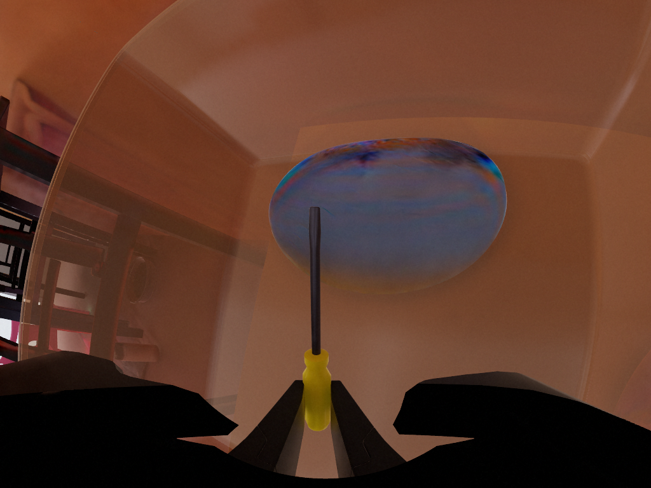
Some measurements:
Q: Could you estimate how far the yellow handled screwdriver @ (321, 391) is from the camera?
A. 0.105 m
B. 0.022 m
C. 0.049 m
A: A
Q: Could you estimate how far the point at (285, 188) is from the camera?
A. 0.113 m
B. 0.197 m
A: B
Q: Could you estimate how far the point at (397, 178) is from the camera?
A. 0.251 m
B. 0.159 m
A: B
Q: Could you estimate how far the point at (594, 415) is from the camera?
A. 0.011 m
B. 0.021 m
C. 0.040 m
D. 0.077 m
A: A
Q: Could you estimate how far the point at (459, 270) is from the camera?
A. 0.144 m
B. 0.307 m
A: A
